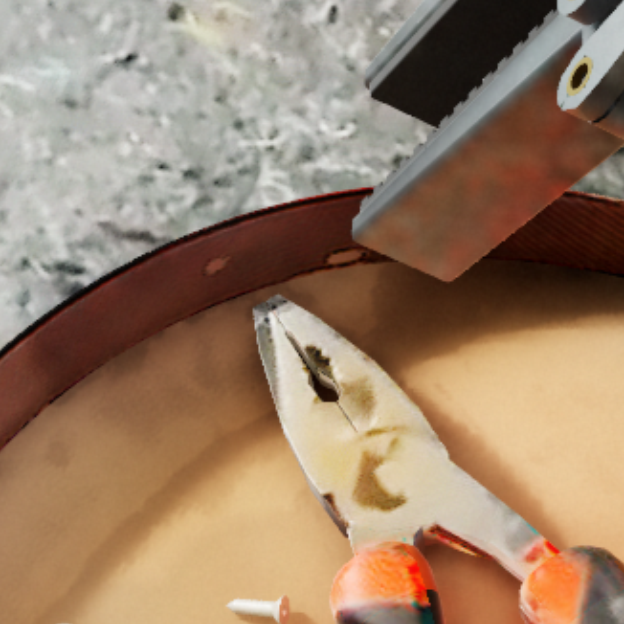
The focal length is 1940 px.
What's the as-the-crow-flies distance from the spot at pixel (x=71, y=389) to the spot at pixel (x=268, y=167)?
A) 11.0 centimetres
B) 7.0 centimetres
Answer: B)
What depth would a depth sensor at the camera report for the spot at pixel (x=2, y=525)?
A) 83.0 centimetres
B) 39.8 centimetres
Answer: B)
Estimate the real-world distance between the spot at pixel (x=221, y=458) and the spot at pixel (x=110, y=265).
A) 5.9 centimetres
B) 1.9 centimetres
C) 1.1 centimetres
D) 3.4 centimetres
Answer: A)
